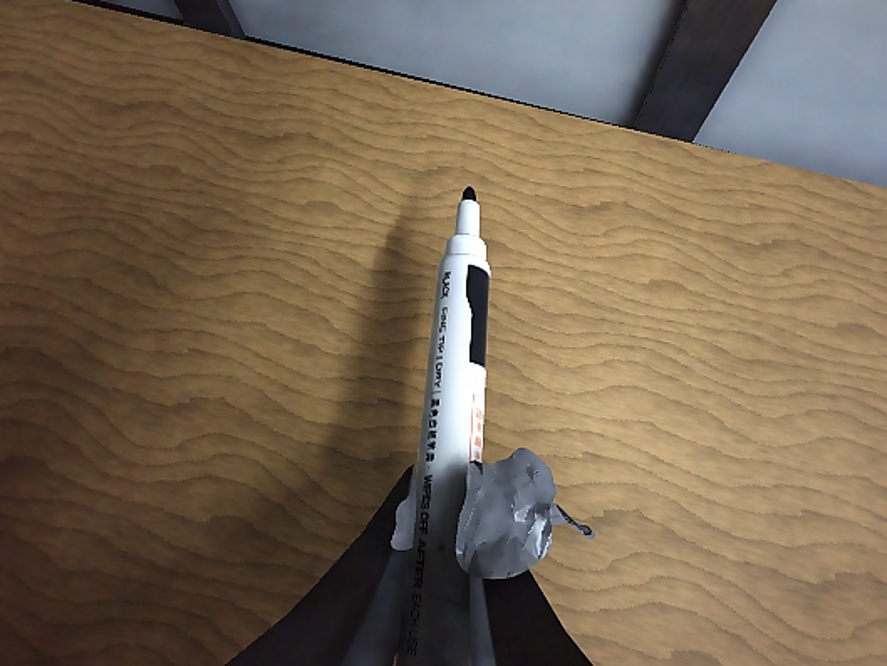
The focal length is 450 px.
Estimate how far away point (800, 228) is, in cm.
16.5
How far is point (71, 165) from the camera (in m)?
0.17
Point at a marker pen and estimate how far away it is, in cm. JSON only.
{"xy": [430, 562], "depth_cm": 8.9}
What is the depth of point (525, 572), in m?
0.08
